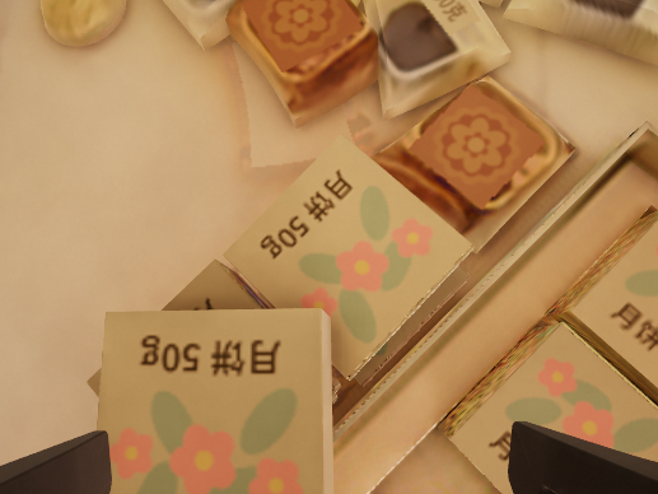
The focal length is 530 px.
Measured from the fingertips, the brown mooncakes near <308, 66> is 0.295 m away.
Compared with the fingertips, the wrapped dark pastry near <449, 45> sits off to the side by 0.098 m to the right.
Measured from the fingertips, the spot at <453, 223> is 0.246 m away.
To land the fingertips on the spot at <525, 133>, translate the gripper 0.136 m to the right, 0.065 m up and 0.228 m forward.
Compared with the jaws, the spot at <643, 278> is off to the right.
